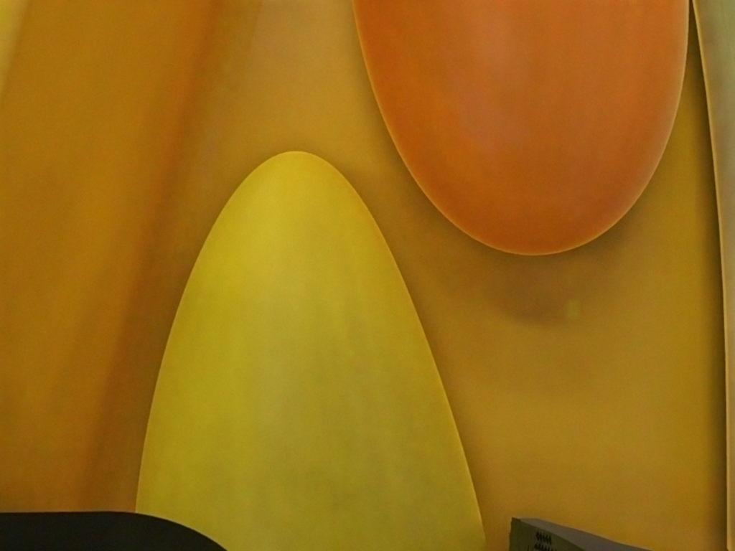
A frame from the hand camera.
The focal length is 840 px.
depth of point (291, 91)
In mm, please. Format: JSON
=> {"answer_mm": 163}
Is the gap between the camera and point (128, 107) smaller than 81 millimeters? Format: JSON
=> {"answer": false}
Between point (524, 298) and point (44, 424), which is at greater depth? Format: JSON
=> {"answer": "point (524, 298)"}
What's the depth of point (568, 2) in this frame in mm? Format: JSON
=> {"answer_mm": 118}
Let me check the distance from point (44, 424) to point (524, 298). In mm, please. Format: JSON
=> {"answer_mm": 89}
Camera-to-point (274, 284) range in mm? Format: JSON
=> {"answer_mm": 120}
